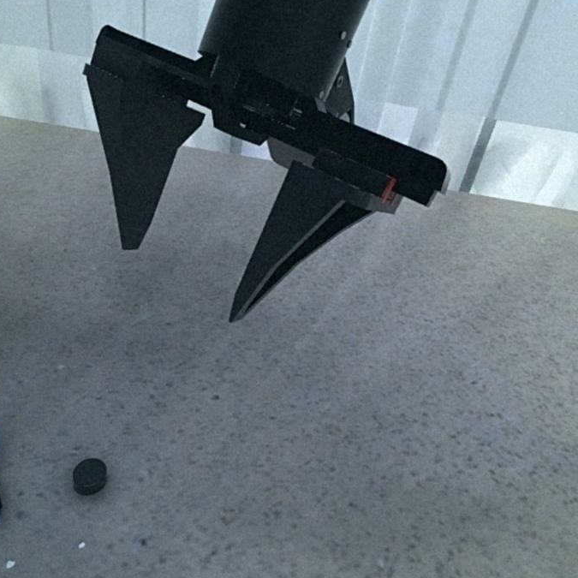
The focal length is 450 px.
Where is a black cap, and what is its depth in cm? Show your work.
Pixel: (91, 484)
Opposite edges: (90, 458), (90, 495)
Span in pixels = 495 - 458 = 37 px
Physical span ≈ 1.5 cm
Depth = focal length * physical span / span in pixels = 450 * 1.5 / 37 = 18.2 cm
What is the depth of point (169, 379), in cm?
26.1
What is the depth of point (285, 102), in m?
0.188
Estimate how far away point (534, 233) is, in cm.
54.9
